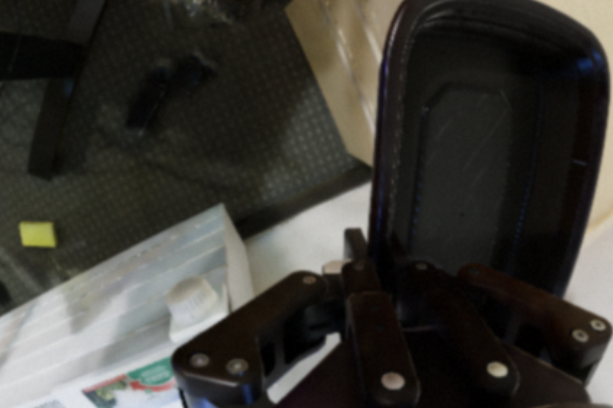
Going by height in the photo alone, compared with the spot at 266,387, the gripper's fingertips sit higher.
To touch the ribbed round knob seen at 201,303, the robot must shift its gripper 14.7 centimeters left, 17.6 centimeters down and 21.0 centimeters forward.
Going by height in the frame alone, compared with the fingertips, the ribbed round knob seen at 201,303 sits lower.
